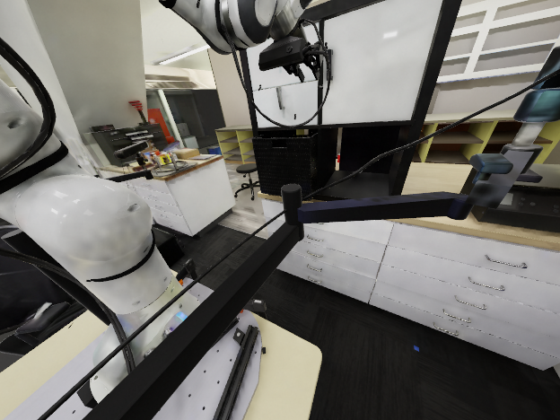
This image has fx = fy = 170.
> Is it the case that the counter drawer located at (480,279) is closer to the camera than pixel (271,52)?
No
> The slotted rail located at (240,363) — depth?
0.386 metres, roughly.
> I want to know how far pixel (175,10) is from the camera.
0.336 metres.
> Pixel (427,177) is how far from the camera?
I'd say 1.106 metres.
> distance camera pixel (93,345)
It's 0.466 metres away.
> Tell me if pixel (212,339) is nearer to the camera than 0.09 metres.
No
> Looking at this photo, what's the depth of pixel (236,341)?
It's about 0.418 metres away.
> Compute the depth of pixel (48,333) in camera coordinates.
Roughly 0.847 metres.
